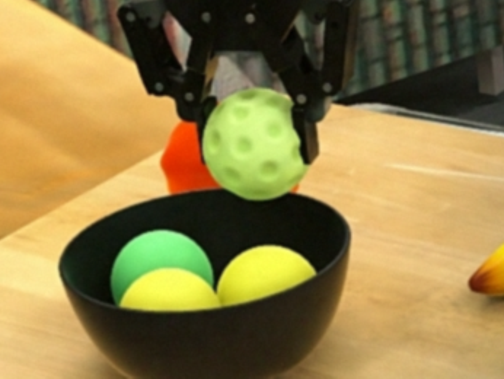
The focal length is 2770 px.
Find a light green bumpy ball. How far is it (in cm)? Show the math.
Pixel: (262, 161)
Endpoints: (238, 92), (266, 199)
Size in the image = √((266 - 238)² + (199 - 92)²) = 111 px
Real size ≈ 6.5 cm
Depth = focal length · real size / size in the image = 2770 · 6.5 / 111 = 162.2 cm
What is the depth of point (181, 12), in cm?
159.4
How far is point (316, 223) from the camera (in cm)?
163.8
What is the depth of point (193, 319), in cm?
152.2
